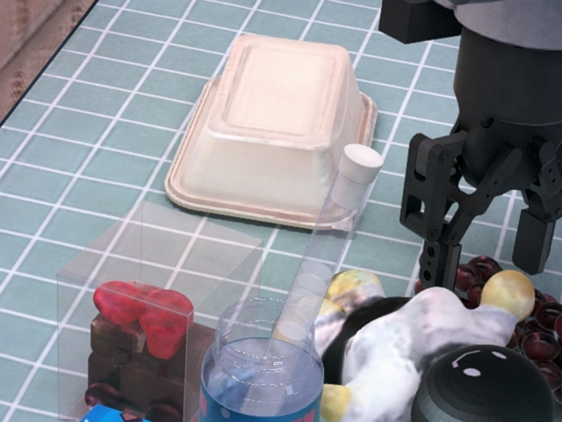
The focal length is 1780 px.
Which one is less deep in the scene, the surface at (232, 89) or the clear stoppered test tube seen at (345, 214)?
The clear stoppered test tube seen at (345, 214)
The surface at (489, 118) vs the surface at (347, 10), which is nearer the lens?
The surface at (489, 118)
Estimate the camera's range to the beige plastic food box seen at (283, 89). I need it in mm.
1220 millimeters
